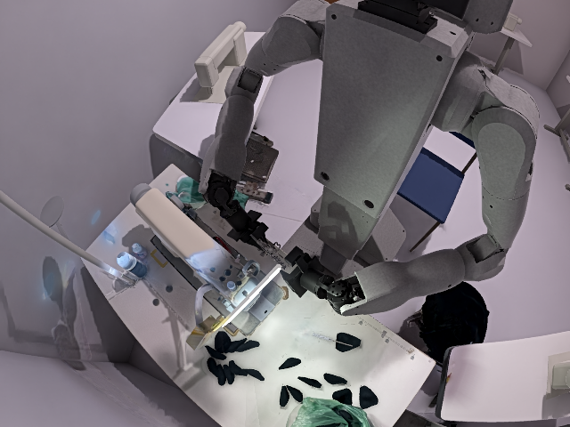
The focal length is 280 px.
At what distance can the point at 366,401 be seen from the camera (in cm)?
63.5

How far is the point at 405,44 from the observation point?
0.274 metres

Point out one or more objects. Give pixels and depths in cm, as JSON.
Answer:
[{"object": "chair", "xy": [433, 174], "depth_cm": 132.4}]

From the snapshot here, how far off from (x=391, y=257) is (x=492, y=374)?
2.366 feet

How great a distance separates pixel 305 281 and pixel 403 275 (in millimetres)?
241

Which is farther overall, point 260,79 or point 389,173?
point 260,79

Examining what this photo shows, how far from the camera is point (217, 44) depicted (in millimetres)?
1127

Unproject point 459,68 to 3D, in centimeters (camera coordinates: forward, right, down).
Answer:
(32.0, 26.1, -21.7)

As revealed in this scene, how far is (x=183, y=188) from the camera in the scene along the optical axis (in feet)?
3.173

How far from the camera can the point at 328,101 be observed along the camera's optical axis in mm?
443

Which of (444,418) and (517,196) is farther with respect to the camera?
(444,418)

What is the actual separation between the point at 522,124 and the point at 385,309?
1.593 feet

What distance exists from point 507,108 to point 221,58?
1210 mm

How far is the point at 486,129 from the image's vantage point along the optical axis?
1.131 ft

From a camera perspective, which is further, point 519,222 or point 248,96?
point 248,96

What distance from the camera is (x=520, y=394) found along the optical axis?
568 millimetres

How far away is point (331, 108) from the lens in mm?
449

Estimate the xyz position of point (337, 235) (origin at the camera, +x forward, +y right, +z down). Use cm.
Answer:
(94.9, 18.4, 7.6)
